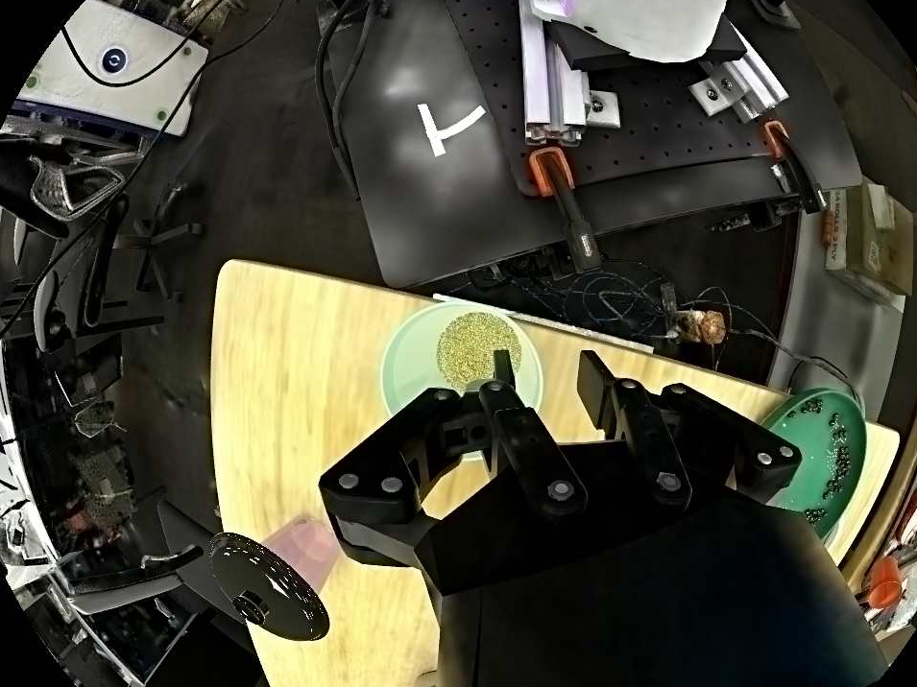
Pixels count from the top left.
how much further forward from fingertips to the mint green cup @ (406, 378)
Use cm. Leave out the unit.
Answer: 1.8
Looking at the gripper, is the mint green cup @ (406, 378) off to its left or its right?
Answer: left
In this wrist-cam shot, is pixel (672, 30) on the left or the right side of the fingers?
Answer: right
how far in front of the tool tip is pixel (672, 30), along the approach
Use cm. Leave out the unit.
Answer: 6.9
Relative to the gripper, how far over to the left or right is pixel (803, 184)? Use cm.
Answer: 28.3 right
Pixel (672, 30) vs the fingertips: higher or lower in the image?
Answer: higher
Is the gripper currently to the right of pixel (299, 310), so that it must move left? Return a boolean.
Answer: true
